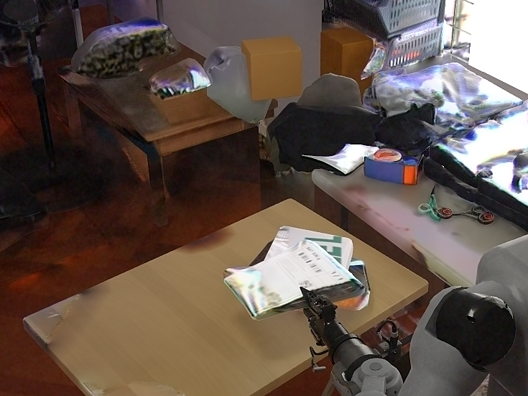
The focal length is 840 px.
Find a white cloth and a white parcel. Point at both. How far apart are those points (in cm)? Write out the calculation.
White cloth: at (348, 156), depth ≈ 231.1 cm
White parcel: at (315, 274), depth ≈ 173.9 cm
Offset in the image plane ≈ 25.8 cm
Depth offset = 231.1 − 173.9 = 57.2 cm
Straight-line distance = √(offset in the image plane² + depth offset²) = √(25.8² + 57.2²) = 62.7 cm
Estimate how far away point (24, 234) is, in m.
3.261
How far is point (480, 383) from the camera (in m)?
1.198
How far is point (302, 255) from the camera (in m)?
1.796
